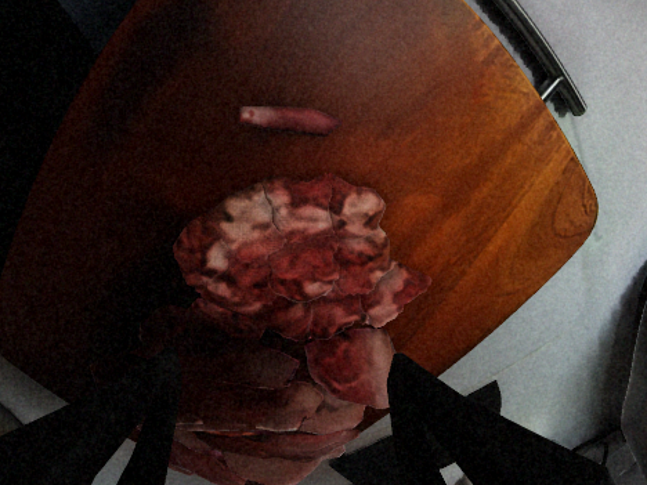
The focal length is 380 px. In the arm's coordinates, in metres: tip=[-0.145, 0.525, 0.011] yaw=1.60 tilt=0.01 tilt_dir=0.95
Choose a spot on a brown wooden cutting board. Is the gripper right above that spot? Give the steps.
Brown wooden cutting board: pixel (364, 57)
Going straight down, the gripper lands at: (286, 245)
Error right in the image: about 0.032 m
Error up in the image: about 0.098 m
Image right, in the arm's axes = (cos(yaw), sin(yaw)) = (cos(1.60), sin(1.60)) = (-0.029, 1.000)
Image up, in the arm's axes = (-sin(yaw), cos(yaw)) = (-1.000, -0.029)
Move = error right * image right + error up * image up = 0.032 * (-0.029, 1.000) + 0.098 * (-1.000, -0.029) = (-0.099, 0.029) m
New position = tip + move = (-0.145, 0.525) + (-0.099, 0.029) = (-0.244, 0.554) m
Length of the move = sqrt((-0.099)^2 + 0.029^2) = 0.103 m
Lined up (within 0.02 m)? 0.103 >= 0.02, so no
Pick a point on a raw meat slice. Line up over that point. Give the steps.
Raw meat slice: pixel (190, 459)
Going straight down, the gripper lands at: (286, 245)
Error right in the image: about -0.069 m
Error up in the image: about -0.167 m
Image right, in the arm's axes = (cos(yaw), sin(yaw)) = (cos(1.60), sin(1.60)) = (-0.029, 1.000)
Image up, in the arm's axes = (-sin(yaw), cos(yaw)) = (-1.000, -0.029)
Move = error right * image right + error up * image up = -0.069 * (-0.029, 1.000) + (-0.167) * (-1.000, -0.029) = (0.169, -0.064) m
New position = tip + move = (-0.145, 0.525) + (0.169, -0.064) = (0.024, 0.461) m
Length of the move = sqrt(0.169^2 + (-0.064)^2) = 0.181 m
Lined up already (within 0.02 m)? 0.181 >= 0.02, so no
